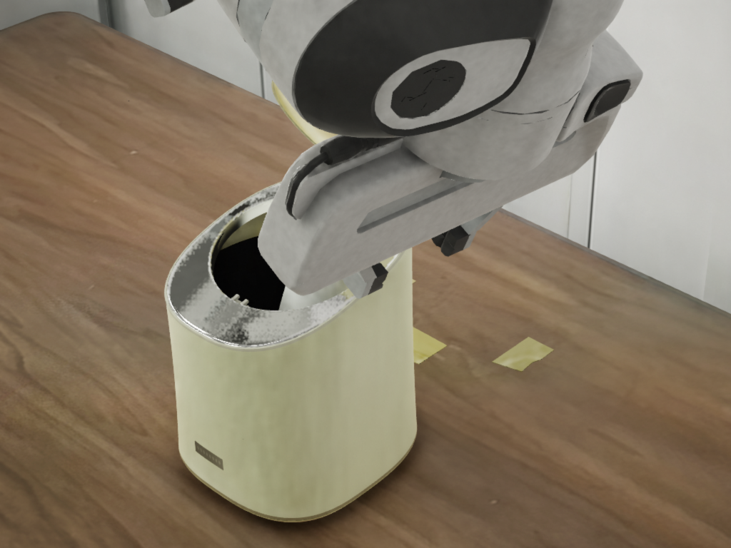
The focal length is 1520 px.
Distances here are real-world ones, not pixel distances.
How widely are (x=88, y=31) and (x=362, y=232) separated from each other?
0.861 m

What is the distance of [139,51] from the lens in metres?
1.459

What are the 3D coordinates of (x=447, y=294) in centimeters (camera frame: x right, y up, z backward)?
(6.0, -1.5, -111.1)

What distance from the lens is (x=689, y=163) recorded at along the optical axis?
117.6 centimetres

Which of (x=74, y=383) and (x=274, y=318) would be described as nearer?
(x=274, y=318)

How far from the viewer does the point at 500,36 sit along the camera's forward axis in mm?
580

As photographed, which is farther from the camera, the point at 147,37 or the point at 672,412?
the point at 147,37

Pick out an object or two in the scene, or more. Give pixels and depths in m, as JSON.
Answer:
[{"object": "cream colored bin", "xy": [285, 414], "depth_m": 0.861}]

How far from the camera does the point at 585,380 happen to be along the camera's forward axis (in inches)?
40.28

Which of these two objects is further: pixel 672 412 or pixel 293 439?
pixel 672 412

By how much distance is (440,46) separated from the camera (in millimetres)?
567

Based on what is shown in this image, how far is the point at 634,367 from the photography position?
1035mm

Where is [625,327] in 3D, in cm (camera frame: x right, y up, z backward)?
(18.4, -3.8, -107.3)

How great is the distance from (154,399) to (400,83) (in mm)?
490

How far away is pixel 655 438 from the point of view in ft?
3.190

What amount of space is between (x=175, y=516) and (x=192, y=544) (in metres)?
0.027

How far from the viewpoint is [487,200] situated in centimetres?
77.5

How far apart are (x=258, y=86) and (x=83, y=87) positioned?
197 mm
